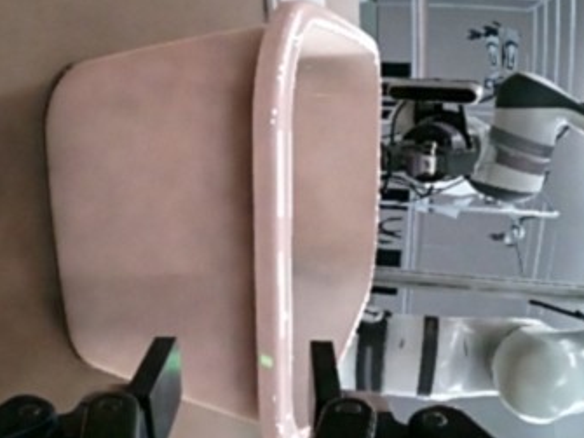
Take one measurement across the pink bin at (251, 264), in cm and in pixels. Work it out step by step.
True span: about 18.4 cm
Opposite edges: (209, 34), (209, 407)
Apparent span = 407 - 34 = 373 px
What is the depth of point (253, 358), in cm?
24.7
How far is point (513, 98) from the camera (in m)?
0.661
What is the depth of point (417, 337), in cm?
66.2
